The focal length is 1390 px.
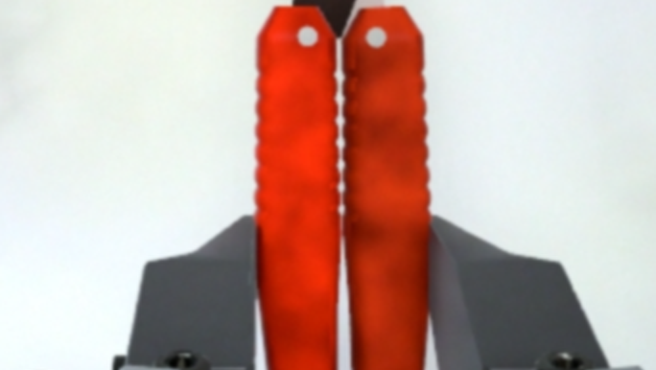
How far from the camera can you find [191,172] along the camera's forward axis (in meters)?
0.242

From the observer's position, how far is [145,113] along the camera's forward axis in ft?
0.805

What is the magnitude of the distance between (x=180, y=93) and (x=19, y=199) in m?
0.035

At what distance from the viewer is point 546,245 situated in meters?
0.238

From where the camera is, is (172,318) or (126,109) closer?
(172,318)

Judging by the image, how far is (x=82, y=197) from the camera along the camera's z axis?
0.245 m

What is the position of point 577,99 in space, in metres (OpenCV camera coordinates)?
(0.042, -0.014, 0.236)

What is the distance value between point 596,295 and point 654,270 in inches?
0.45

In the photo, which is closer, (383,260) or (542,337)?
(542,337)

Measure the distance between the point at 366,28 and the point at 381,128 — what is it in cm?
1.3

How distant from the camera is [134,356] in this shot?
13.7 cm

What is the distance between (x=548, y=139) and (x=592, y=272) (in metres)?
0.024

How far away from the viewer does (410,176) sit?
0.184 m

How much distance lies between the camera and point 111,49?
247 mm

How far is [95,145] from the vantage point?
0.810 ft

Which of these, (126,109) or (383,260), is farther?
(126,109)

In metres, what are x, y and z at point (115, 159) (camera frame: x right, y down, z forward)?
(-0.037, -0.004, 0.245)
